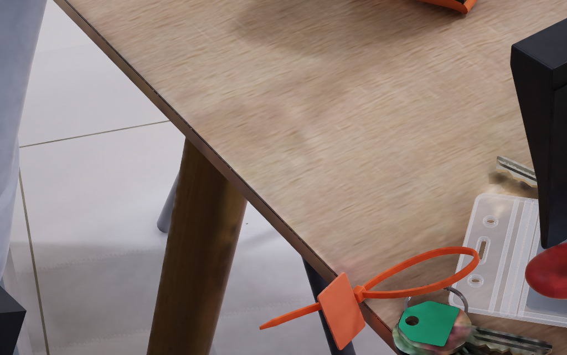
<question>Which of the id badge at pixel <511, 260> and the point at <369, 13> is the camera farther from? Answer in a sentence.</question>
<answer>Between the id badge at pixel <511, 260> and the point at <369, 13>, the one lying at greater depth is the point at <369, 13>.</answer>
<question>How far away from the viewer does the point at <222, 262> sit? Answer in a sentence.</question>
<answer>The distance between the lens and the point at <222, 262> is 101.9 centimeters.</answer>
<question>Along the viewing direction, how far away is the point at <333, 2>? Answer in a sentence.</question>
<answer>The estimated depth of the point at <333, 2> from the camera is 71.0 centimeters.</answer>
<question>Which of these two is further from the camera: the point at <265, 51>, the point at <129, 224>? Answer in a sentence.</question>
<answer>In this photo, of the point at <265, 51> and the point at <129, 224>, the more distant one is the point at <129, 224>.</answer>
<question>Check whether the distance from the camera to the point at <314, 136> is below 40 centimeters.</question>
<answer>no</answer>
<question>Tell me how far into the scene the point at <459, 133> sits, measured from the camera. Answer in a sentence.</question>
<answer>Looking through the camera, the point at <459, 133> is about 62.7 centimeters away.</answer>
